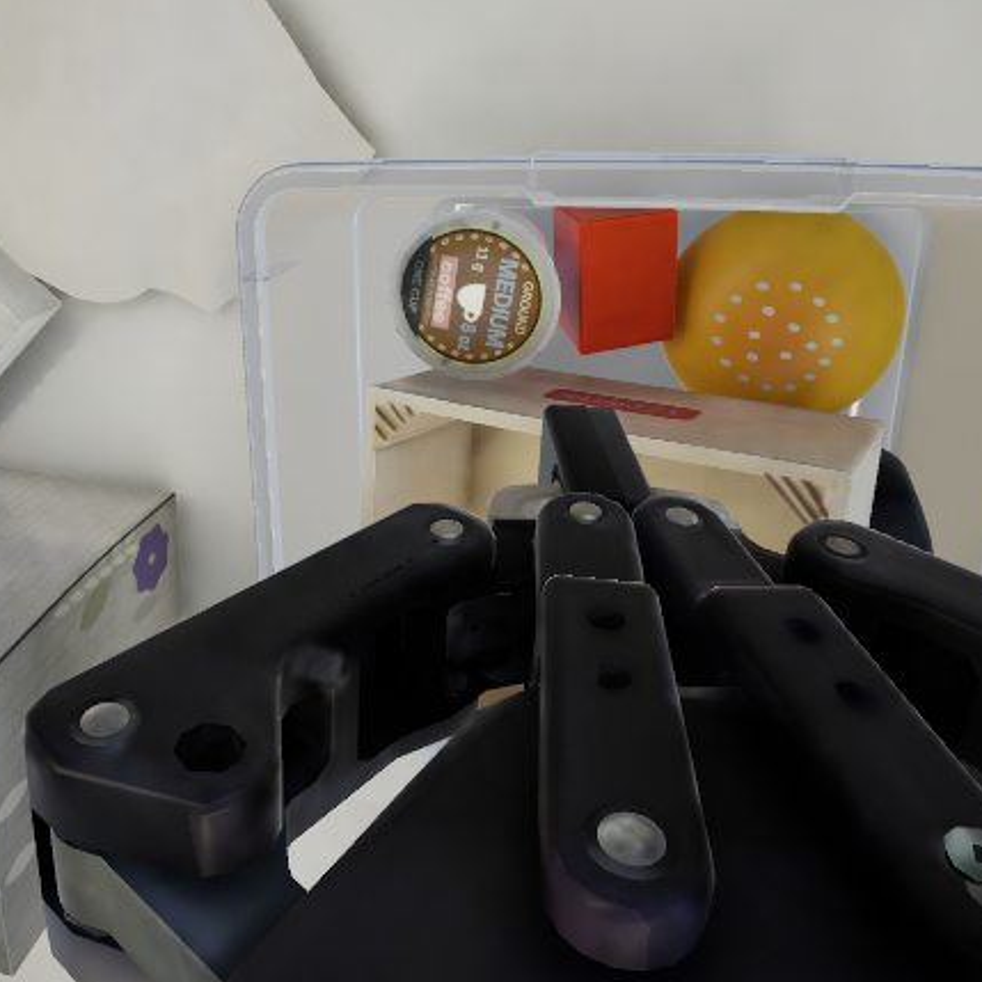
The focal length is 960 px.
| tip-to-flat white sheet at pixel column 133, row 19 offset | left: 12 cm, up: 7 cm, forward: 16 cm |
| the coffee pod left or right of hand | left |
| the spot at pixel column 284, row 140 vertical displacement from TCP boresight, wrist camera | up: 3 cm |
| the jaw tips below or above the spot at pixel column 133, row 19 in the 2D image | below |
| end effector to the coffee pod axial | 12 cm |
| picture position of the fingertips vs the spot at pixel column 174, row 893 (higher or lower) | higher |
